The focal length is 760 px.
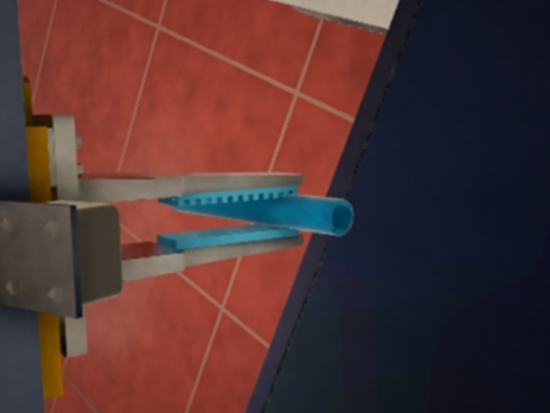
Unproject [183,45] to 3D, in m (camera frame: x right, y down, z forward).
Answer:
(-0.182, -0.320, 1.524)

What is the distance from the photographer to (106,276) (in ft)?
0.62

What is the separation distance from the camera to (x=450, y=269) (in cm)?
31.0

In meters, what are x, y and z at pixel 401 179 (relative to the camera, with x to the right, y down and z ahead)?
(0.054, -0.011, 0.328)

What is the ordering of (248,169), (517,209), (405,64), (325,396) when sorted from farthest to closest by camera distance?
(248,169), (325,396), (405,64), (517,209)

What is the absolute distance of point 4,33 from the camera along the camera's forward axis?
0.644ft

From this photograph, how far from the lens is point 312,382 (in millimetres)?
358

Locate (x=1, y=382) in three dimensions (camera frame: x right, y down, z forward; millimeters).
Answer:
(-74, 48, 204)

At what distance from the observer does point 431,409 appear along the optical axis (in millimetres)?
314

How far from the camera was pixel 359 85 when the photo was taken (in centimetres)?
122.1

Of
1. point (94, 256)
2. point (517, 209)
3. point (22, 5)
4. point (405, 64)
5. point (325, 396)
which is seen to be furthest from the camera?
point (22, 5)

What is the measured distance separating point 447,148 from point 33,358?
18.5cm

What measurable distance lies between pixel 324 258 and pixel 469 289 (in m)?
0.07

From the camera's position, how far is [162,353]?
5.071ft

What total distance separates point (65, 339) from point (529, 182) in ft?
0.58

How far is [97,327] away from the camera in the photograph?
1710 mm

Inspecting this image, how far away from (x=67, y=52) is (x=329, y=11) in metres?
1.22

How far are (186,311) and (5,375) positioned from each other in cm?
130.8

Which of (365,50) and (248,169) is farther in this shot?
(248,169)

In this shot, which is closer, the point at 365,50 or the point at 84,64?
the point at 365,50

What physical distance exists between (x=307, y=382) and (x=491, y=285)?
0.11 meters

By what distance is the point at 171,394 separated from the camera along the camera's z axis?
4.994 ft

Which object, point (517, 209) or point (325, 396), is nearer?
point (517, 209)
